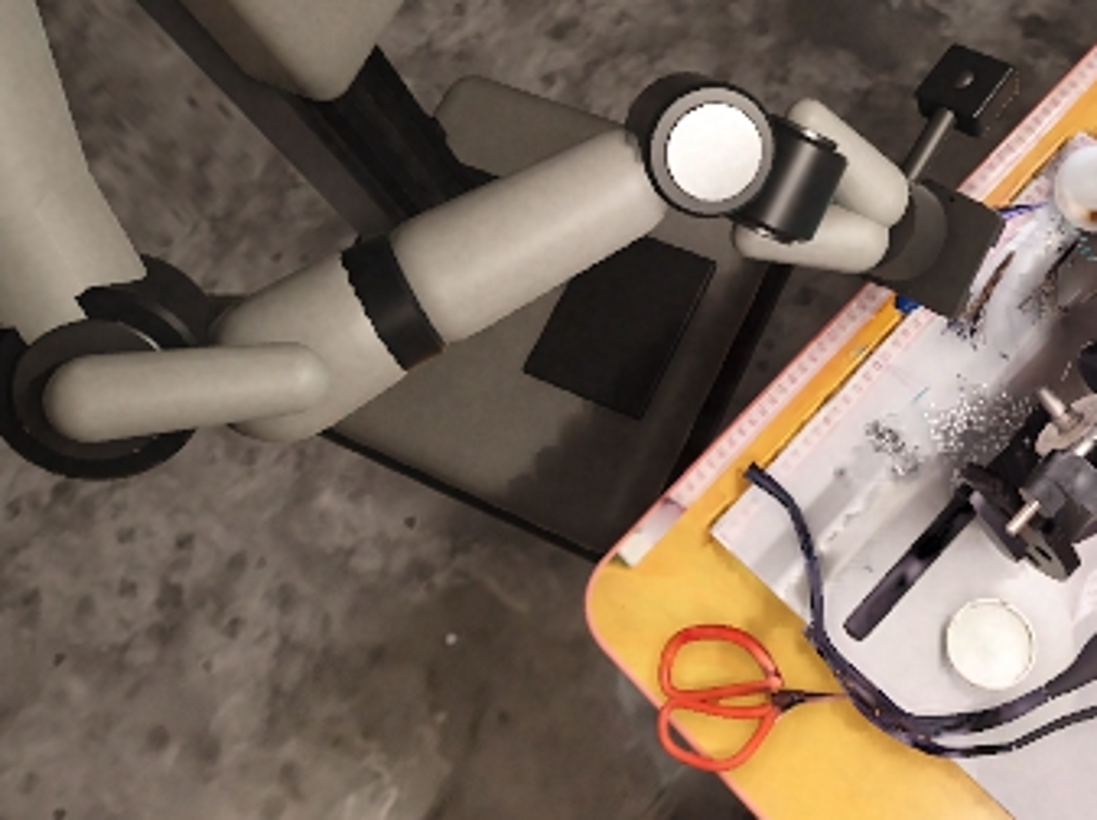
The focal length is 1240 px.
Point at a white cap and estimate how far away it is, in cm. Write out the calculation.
Position in the image: (1004, 652)
Edges: (991, 599), (991, 689)
Span in pixels = 689 − 599 = 90 px
Real span ≈ 5.2 cm
Distance = focal length × real span ÷ span in pixels = 1240 × 5.2 ÷ 90 = 71.6 cm
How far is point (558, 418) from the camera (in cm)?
134.0
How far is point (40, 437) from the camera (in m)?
0.518
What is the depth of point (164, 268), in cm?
56.4
